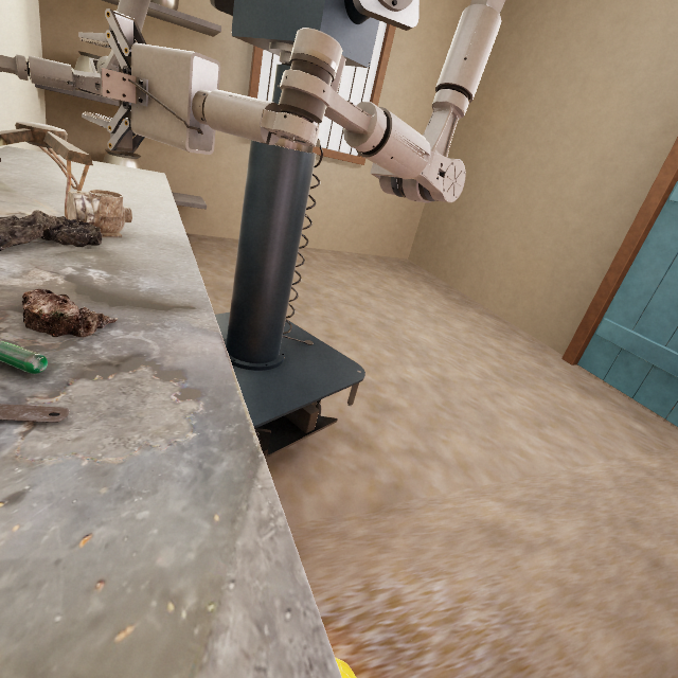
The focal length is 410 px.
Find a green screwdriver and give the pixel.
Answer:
(30, 364)

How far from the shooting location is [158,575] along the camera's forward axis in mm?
315

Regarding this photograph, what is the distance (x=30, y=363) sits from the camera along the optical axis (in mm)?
471

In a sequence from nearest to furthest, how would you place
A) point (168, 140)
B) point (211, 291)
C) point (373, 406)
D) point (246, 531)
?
1. point (246, 531)
2. point (168, 140)
3. point (373, 406)
4. point (211, 291)

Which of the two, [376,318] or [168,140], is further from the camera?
[376,318]

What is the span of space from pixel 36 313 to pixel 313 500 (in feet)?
2.58

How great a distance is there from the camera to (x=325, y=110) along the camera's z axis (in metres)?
0.43

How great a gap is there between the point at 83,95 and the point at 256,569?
277.7 cm

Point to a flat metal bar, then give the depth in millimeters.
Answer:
(42, 415), 427 millimeters

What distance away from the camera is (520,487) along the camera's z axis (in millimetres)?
1325

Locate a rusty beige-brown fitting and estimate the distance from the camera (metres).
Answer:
(103, 212), 0.922 metres

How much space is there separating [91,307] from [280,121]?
45.7 cm

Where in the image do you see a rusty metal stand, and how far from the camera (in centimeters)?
(29, 136), 104.0 centimeters

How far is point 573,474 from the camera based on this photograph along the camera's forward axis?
4.774 ft

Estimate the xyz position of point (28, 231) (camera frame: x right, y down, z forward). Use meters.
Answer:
(-0.602, -0.208, 0.797)

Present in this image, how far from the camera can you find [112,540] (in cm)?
33.1

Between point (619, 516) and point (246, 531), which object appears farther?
point (619, 516)

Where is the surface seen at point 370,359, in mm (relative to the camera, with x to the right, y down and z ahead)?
(144, 95, 1893)

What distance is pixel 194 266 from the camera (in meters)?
0.93

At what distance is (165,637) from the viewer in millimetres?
280

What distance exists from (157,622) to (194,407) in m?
0.25
